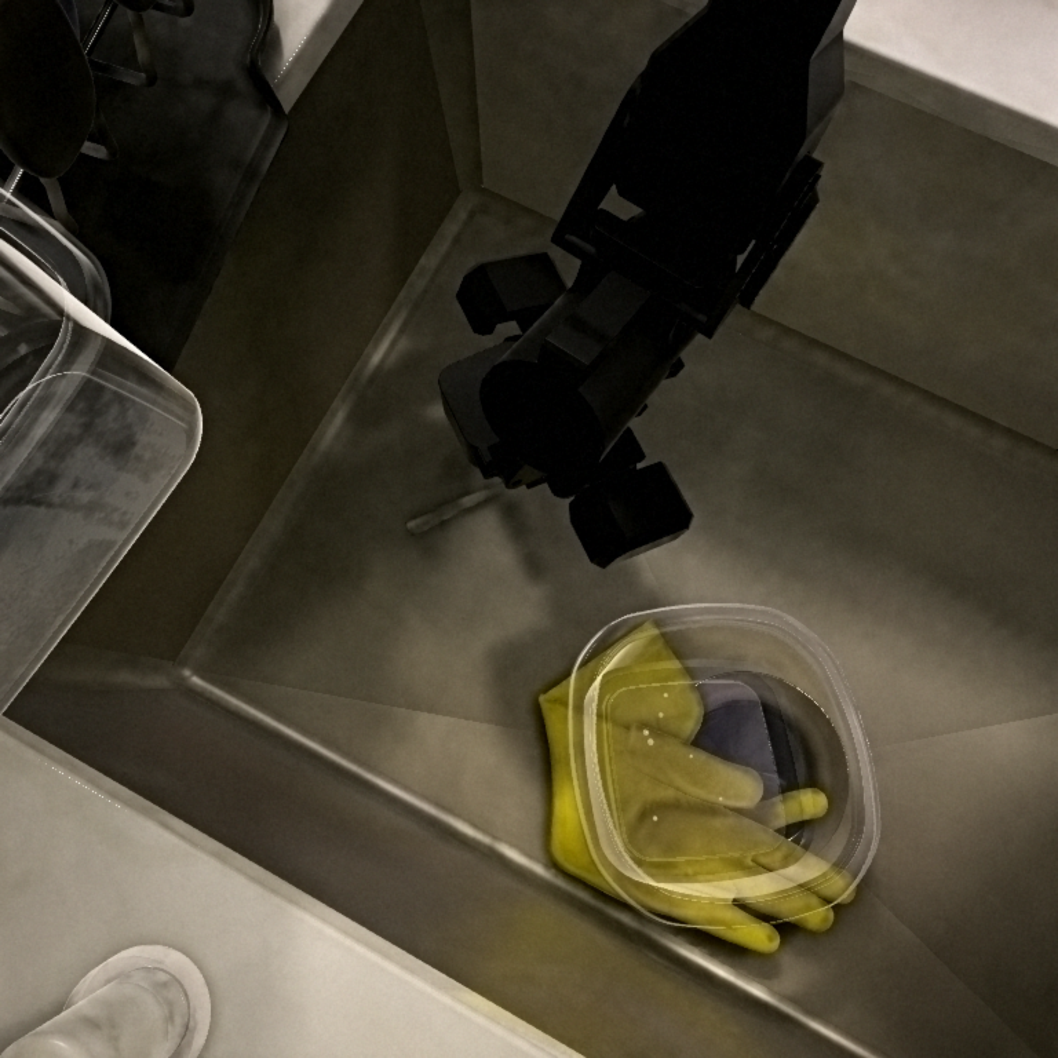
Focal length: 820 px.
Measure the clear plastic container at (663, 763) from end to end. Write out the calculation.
Real span: about 17.2 cm
Edge pixels: (694, 605), (748, 928)
Span in the image = sqrt((748 - 694)^2 + (928 - 605)^2) = 327 px
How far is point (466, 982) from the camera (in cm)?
30.1
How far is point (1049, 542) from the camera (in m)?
0.537
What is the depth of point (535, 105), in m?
0.485
